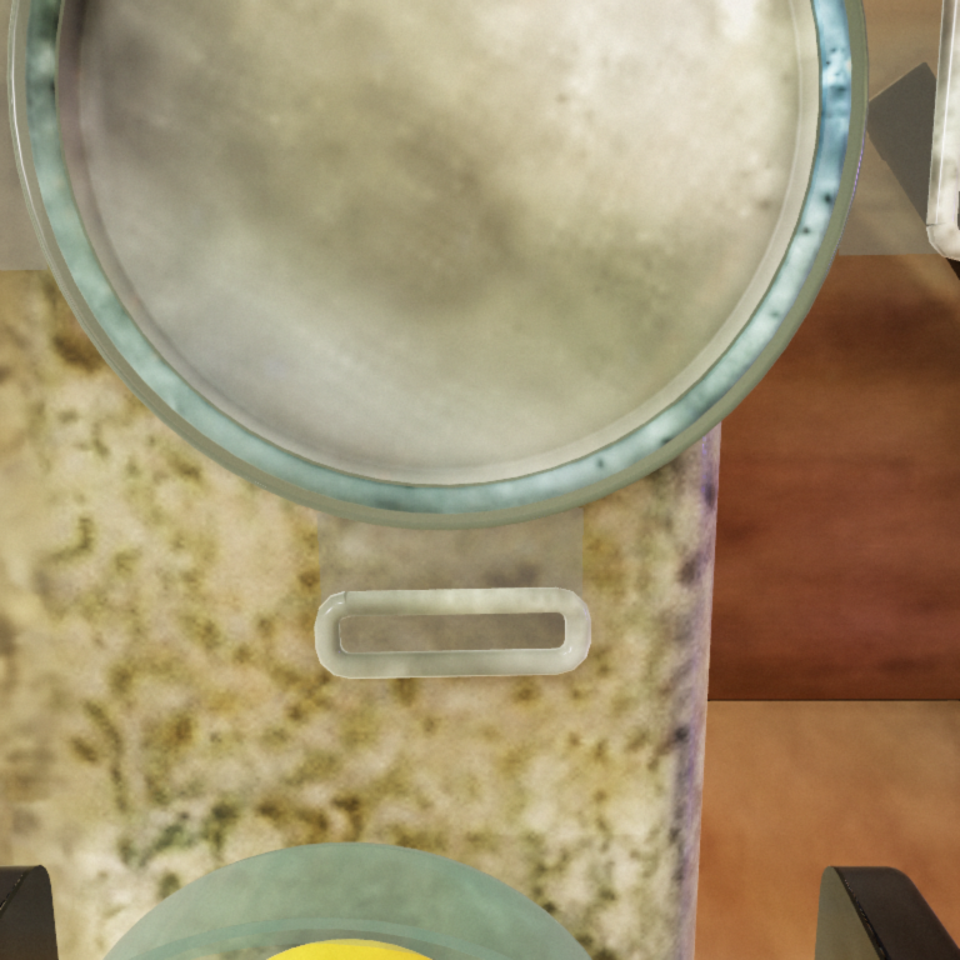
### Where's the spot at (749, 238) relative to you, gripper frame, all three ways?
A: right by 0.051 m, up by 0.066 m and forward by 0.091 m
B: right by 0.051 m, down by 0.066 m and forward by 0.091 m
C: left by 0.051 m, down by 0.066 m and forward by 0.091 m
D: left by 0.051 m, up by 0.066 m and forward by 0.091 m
A

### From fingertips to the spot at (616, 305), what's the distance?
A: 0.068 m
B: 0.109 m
B

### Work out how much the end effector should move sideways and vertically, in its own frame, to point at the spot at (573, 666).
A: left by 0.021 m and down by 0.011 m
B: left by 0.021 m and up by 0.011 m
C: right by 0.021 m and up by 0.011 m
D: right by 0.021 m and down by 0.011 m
D

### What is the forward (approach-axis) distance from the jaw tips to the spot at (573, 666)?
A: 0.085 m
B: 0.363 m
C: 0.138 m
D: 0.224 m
A

